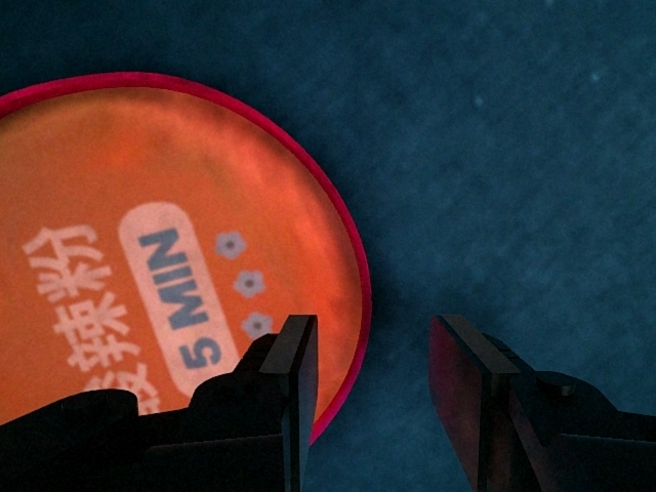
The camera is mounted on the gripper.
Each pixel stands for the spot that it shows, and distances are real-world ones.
distance from point (313, 286) to point (217, 381) is roughly 0.049 meters
In the depth comparison of point (147, 319) and point (470, 446), the closer one is point (470, 446).
Looking at point (217, 381) and point (364, 301), the camera sits closer to point (217, 381).
Relative to the camera, point (470, 416) sits at a depth of 0.072 meters.
The actual distance between point (6, 386) and point (470, 416) is close to 0.118 meters.
From the look of it, point (6, 386) is 0.114 meters from the camera.
From the look of it, point (313, 286) is 0.109 meters from the camera.
